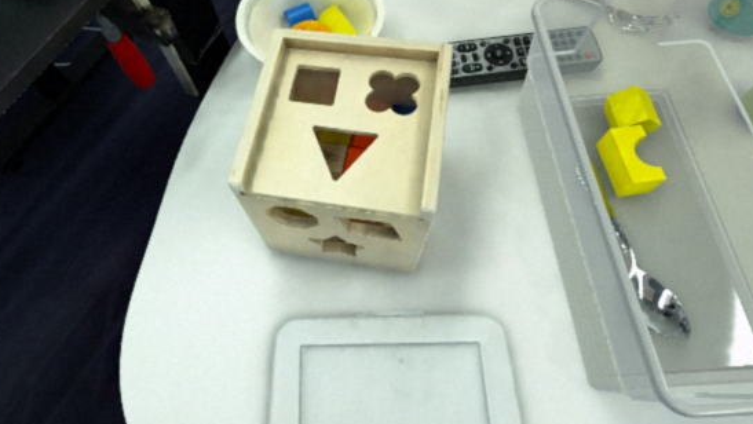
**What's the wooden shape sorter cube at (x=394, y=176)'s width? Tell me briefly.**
About 0.140 m.

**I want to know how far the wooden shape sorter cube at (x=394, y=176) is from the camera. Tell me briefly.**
The camera is 0.314 m from the wooden shape sorter cube at (x=394, y=176).

